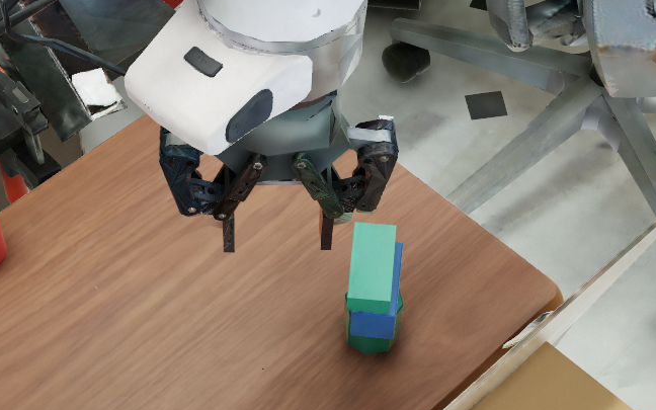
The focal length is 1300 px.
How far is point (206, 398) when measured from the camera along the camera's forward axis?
0.88m

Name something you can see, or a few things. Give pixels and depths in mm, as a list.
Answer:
- flat green block [376,271]: 842 mm
- grey chair [637,45]: 1382 mm

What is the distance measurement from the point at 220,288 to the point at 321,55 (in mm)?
317

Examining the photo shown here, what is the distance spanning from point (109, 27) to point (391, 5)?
1.05 metres

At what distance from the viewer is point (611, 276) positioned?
840 mm

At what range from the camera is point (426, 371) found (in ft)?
2.94

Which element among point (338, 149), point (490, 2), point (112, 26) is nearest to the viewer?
point (338, 149)

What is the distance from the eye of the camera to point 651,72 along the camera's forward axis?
1412 millimetres

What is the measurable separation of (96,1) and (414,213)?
0.38 metres

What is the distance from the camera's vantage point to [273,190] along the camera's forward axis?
988 mm

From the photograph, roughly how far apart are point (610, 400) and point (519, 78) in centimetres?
117.7

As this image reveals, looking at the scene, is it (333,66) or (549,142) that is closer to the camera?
(333,66)

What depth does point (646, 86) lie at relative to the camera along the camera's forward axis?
142.8 cm

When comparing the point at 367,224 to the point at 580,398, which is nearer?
the point at 580,398

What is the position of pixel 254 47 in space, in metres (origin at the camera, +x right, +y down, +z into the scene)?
(-0.037, -0.079, 0.647)

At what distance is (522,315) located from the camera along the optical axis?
92.4 cm

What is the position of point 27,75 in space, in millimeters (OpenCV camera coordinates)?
(-254, -110, 1099)

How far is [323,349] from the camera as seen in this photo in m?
0.90
